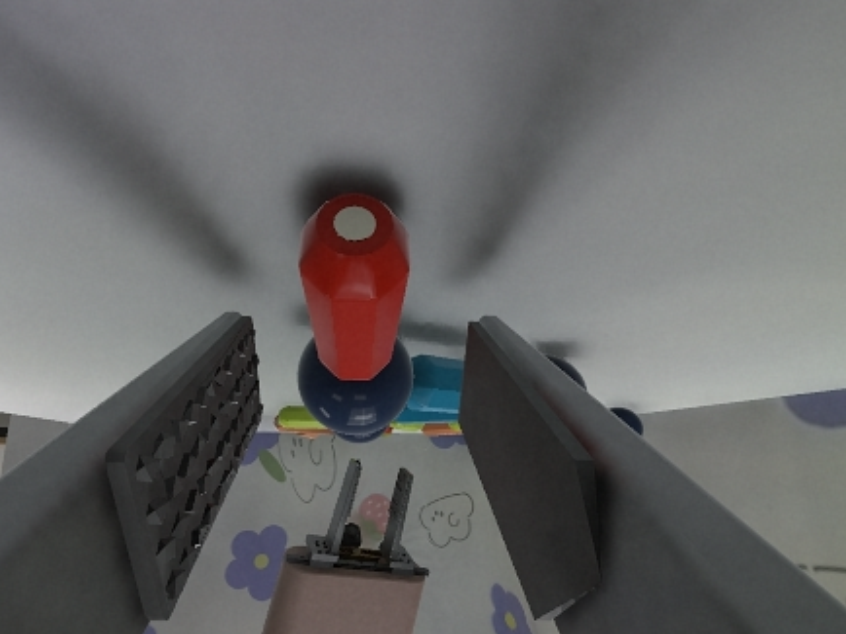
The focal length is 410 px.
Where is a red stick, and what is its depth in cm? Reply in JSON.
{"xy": [351, 287], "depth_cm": 6.0}
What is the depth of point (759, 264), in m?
0.090
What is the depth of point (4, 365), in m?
0.190
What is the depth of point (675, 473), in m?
0.038
